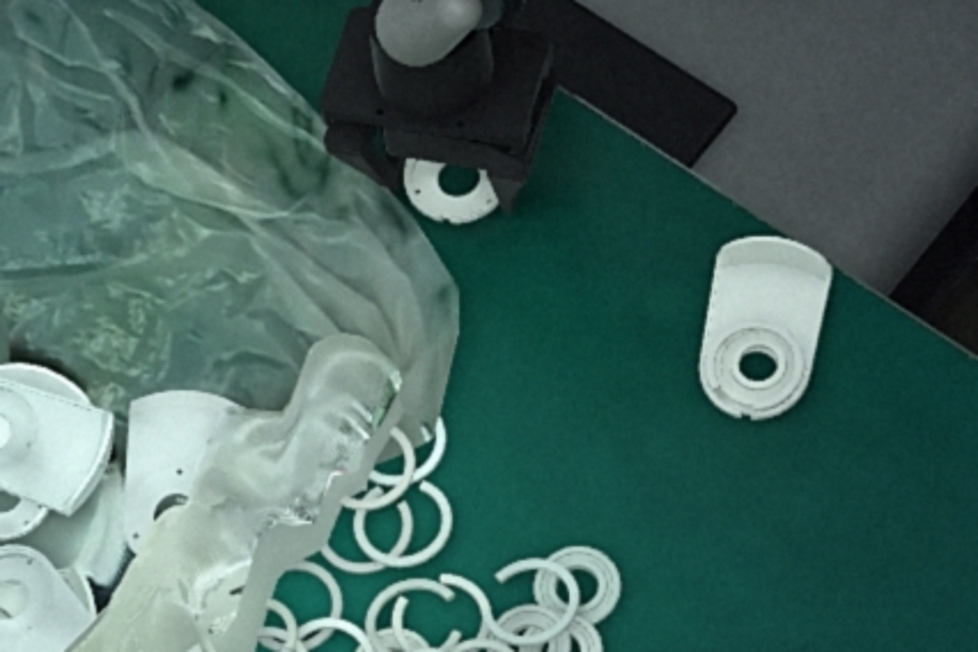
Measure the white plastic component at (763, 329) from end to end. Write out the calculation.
Physical size ~ 8.9 cm
Endpoints: (749, 415), (779, 238)
Apparent size = sqrt((779 - 749)**2 + (415 - 238)**2) = 180 px
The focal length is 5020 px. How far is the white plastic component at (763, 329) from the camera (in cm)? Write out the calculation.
Depth = focal length * physical size / apparent size = 5020 * 8.9 / 180 = 248.2 cm
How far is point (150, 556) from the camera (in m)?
2.384
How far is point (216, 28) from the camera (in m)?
2.552
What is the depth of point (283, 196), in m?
2.514
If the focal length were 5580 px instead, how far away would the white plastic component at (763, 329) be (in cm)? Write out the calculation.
Depth = focal length * physical size / apparent size = 5580 * 8.9 / 180 = 275.9 cm
